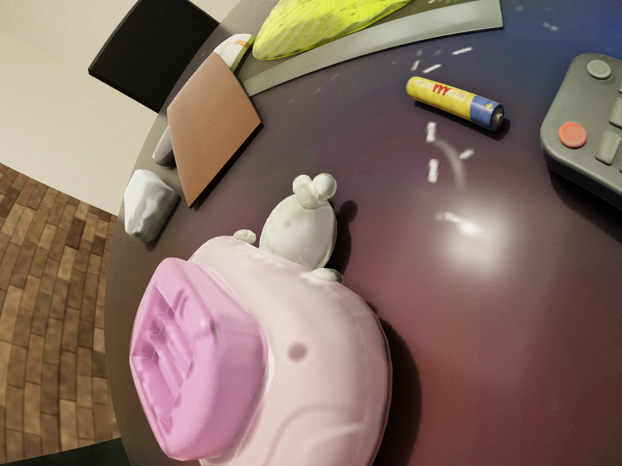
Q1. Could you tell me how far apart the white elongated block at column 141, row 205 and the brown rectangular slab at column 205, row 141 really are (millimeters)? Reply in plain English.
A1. The actual distance between the white elongated block at column 141, row 205 and the brown rectangular slab at column 205, row 141 is close to 89 millimetres.

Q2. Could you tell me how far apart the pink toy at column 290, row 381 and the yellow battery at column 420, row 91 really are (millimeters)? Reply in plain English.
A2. The actual distance between the pink toy at column 290, row 381 and the yellow battery at column 420, row 91 is close to 113 millimetres.

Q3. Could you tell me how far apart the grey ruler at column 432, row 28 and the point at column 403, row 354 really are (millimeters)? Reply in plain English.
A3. The actual distance between the grey ruler at column 432, row 28 and the point at column 403, row 354 is close to 155 millimetres.

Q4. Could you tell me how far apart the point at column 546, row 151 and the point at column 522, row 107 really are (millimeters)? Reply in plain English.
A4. The actual distance between the point at column 546, row 151 and the point at column 522, row 107 is close to 36 millimetres.

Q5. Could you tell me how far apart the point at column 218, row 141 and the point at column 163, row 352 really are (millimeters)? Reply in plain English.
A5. The actual distance between the point at column 218, row 141 and the point at column 163, row 352 is close to 167 millimetres.

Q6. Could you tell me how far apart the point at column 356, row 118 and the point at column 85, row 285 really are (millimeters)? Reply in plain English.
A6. The actual distance between the point at column 356, row 118 and the point at column 85, row 285 is close to 901 millimetres.

